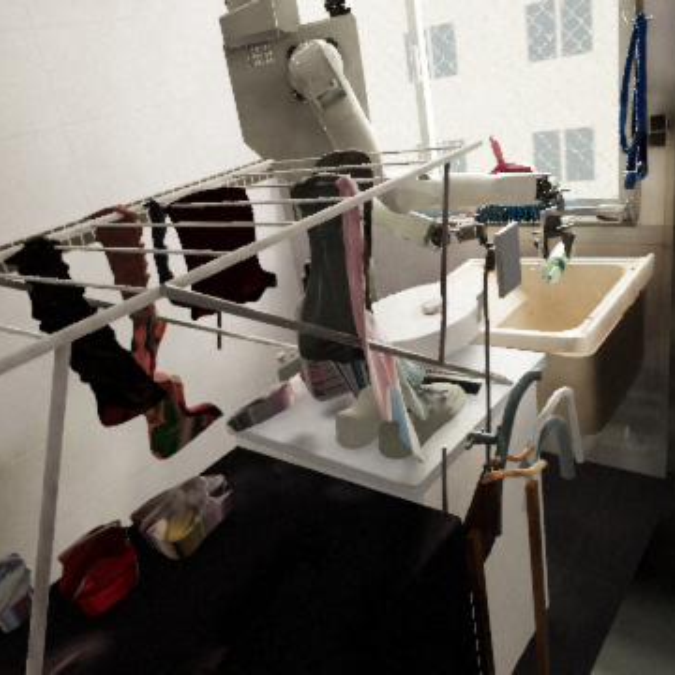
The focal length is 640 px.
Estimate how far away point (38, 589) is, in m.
0.582
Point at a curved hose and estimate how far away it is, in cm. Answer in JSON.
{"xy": [548, 426], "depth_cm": 148.9}
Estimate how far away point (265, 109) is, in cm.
187.8
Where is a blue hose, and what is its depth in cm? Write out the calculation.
Pixel: (636, 149)
Endpoints: (632, 189), (638, 13)
Span in pixels = sqrt((638 - 632)^2 + (189 - 13)^2) = 176 px
Actual span ≈ 44.3 cm
Depth = focal length * actual span / span in pixels = 640 * 44.3 / 176 = 161.1 cm
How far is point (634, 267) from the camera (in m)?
1.846
